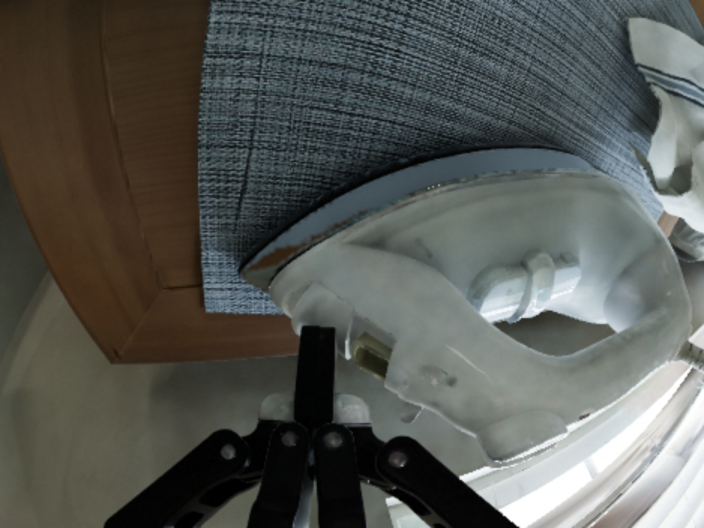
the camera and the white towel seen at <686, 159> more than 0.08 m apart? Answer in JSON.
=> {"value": true}
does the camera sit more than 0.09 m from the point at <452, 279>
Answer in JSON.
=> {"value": true}
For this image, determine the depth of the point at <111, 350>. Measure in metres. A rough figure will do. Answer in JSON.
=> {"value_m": 0.19}
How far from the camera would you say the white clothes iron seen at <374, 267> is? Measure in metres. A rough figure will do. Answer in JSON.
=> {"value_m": 0.12}
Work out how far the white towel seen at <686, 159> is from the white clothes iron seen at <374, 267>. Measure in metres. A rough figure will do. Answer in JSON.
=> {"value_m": 0.26}
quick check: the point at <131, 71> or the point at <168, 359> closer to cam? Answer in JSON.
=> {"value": "point at <131, 71>"}
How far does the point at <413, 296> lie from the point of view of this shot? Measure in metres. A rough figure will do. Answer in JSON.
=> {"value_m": 0.12}
